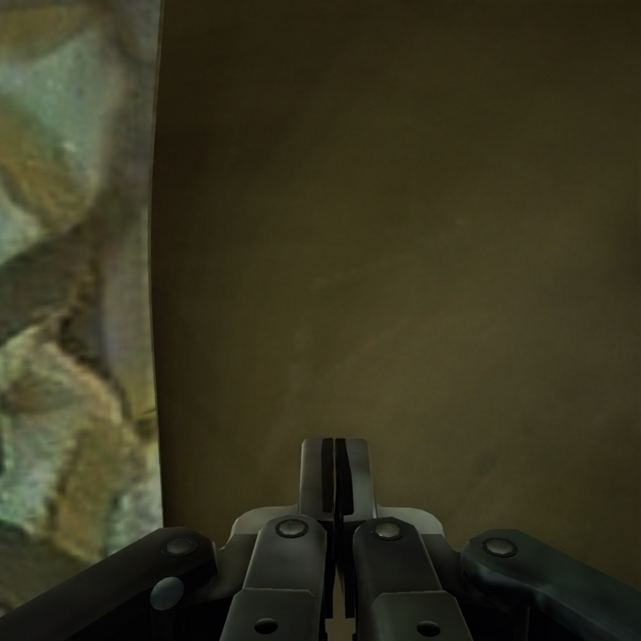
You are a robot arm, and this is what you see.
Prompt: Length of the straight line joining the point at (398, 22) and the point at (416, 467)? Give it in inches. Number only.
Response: 9.7

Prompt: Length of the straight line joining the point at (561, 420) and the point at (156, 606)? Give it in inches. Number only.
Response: 5.4

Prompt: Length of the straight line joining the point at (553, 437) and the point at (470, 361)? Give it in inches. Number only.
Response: 1.3

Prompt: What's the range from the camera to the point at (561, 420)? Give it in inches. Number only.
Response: 8.1

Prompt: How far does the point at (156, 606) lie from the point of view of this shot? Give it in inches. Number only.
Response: 4.3

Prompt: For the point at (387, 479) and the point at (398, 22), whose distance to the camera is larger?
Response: point at (398, 22)

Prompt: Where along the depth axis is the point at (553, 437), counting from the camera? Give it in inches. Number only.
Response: 8.0

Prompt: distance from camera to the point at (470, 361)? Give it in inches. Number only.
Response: 8.8

